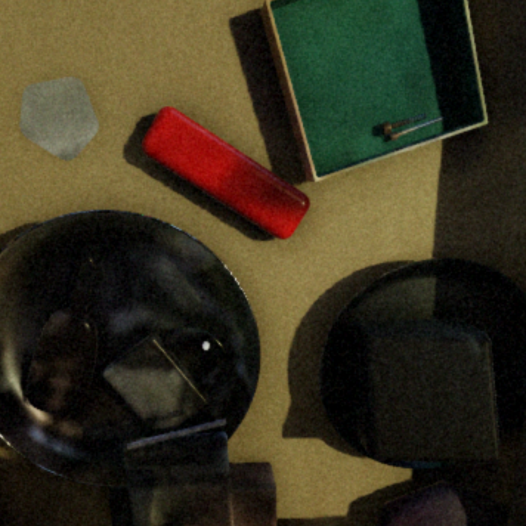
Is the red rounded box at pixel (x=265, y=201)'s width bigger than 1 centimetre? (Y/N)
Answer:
Y
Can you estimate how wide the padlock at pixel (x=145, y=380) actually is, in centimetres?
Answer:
The padlock at pixel (x=145, y=380): about 5.3 centimetres.
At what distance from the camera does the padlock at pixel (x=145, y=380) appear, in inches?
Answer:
8.9 inches or so.
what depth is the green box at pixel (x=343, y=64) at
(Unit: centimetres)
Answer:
20.0 centimetres from the camera.
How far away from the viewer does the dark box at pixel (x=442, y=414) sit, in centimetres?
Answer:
Approximately 20.5 centimetres.
